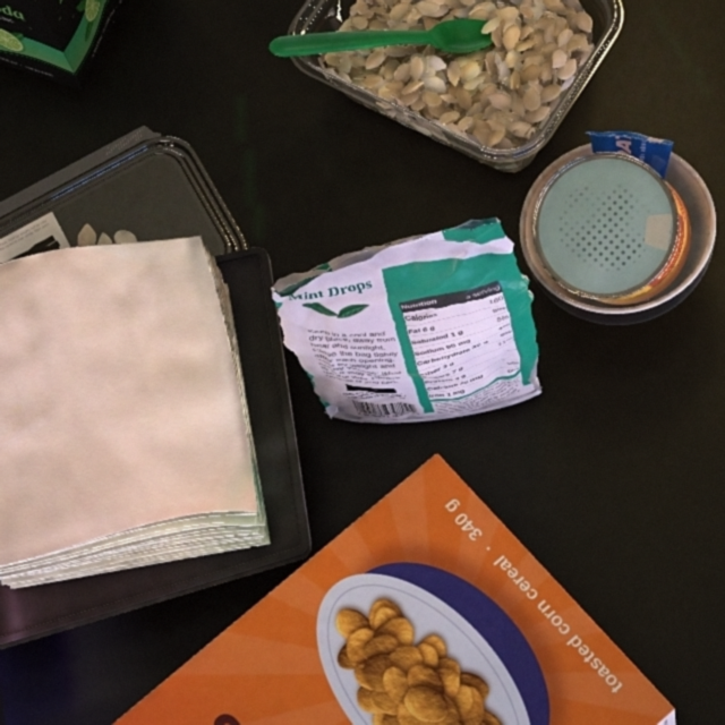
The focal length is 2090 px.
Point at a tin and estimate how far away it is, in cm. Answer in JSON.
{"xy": [617, 228], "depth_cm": 120.8}
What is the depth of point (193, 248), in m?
1.254
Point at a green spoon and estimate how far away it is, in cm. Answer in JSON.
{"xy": [462, 40], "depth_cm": 134.5}
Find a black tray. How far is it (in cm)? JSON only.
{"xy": [49, 606], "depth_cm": 122.6}
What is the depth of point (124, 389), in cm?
122.2
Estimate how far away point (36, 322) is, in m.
1.247
